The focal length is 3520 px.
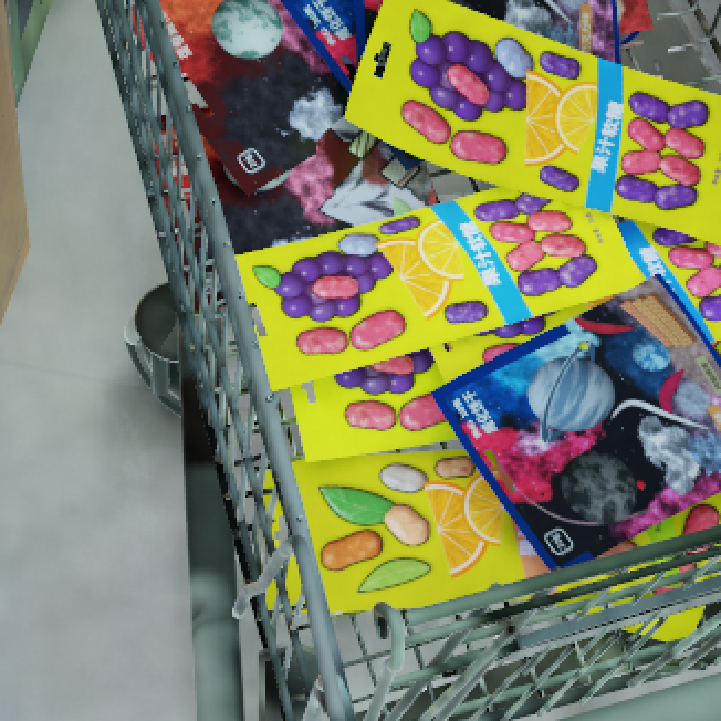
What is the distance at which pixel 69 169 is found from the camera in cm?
267.4

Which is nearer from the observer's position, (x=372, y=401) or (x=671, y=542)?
(x=671, y=542)

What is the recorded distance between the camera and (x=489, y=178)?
6.847 feet

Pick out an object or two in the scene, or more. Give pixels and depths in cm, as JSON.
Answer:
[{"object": "dark blue packet", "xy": [629, 414], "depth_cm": 201.6}, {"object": "grey wire shopping cart", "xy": [169, 368], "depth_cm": 250.6}]

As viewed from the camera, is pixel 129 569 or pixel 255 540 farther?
pixel 129 569

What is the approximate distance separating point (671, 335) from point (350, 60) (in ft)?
0.845

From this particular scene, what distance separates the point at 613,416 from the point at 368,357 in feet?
0.476

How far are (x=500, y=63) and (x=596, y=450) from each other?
25.0 cm

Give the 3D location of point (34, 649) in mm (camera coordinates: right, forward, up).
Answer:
(-228, 2459, -202)

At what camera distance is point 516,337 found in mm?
2043

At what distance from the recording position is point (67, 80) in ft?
8.917

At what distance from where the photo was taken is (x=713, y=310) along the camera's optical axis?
2062mm

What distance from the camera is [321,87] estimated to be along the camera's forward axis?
2.112m

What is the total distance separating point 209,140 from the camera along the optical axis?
2.082 metres

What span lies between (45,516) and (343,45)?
54.8cm

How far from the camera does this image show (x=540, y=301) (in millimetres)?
2047

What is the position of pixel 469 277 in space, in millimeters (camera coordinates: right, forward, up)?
(64, 2050, 48)
